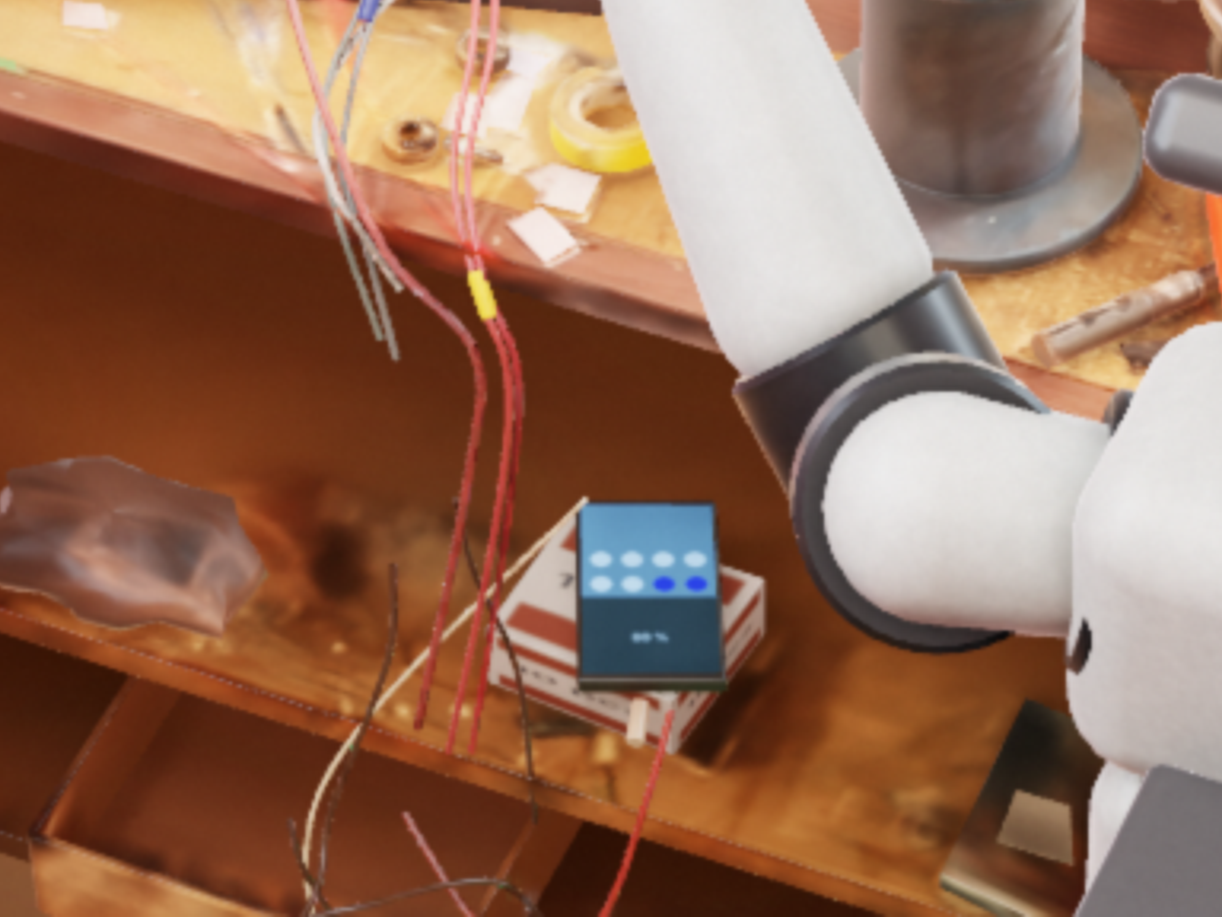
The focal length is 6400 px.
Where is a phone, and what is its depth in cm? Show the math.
Pixel: (669, 625)
Edge pixels: (575, 597), (721, 597)
Size in the image = 721 - 575 = 146 px
Actual size ≈ 7.0 cm
Depth = focal length · actual size / size in the image = 6400 · 7.0 / 146 = 306.8 cm
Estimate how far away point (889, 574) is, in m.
2.066
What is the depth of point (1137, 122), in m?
2.880
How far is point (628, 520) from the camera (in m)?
3.129
